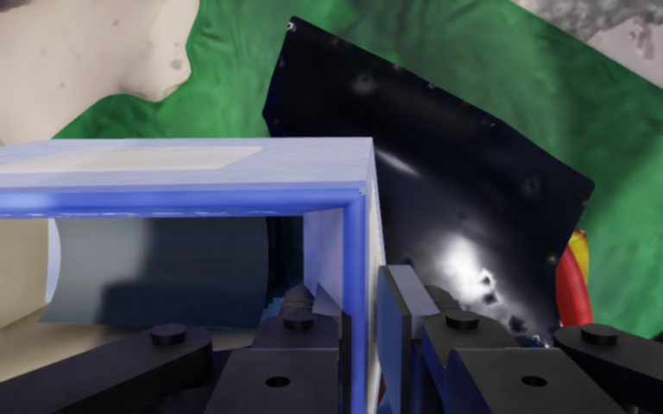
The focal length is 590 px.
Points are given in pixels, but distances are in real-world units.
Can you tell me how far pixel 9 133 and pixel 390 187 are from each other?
397 millimetres

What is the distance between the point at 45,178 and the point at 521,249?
0.200m

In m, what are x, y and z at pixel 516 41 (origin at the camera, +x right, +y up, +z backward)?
(0.142, 0.127, -0.454)

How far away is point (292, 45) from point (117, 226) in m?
0.145

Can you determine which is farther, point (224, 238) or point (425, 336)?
point (224, 238)

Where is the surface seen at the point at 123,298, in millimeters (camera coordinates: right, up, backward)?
(-67, -30, -191)

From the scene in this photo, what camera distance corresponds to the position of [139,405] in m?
0.073

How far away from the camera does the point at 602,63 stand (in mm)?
449

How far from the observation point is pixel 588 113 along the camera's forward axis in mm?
455

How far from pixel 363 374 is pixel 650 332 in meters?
0.454

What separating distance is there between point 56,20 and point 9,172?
41.8 cm

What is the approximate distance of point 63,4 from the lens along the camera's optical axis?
1.617 feet

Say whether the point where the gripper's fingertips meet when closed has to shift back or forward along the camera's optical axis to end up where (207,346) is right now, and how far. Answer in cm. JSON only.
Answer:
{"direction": "back", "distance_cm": 4.6}

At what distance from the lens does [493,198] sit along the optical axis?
0.263 meters

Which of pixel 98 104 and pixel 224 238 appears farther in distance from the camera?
pixel 98 104

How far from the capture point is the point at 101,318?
7.30 inches

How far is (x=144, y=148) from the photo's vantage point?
18.7cm

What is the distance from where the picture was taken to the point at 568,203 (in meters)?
0.271

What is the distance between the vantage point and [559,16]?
45.3 centimetres

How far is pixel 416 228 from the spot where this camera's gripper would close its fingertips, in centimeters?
13.6

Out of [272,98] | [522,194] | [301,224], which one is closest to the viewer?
[301,224]

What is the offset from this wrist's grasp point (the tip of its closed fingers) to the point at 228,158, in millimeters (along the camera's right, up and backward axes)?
(-34, 37, -24)

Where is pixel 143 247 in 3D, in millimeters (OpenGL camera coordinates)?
(-62, -14, -195)

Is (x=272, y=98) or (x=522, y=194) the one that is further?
(x=272, y=98)

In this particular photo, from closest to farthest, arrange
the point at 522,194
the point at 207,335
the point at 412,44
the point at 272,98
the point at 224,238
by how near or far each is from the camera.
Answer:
the point at 207,335 < the point at 224,238 < the point at 522,194 < the point at 272,98 < the point at 412,44

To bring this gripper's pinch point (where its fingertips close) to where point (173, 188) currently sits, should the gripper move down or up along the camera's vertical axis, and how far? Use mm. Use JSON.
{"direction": "up", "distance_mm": 27}
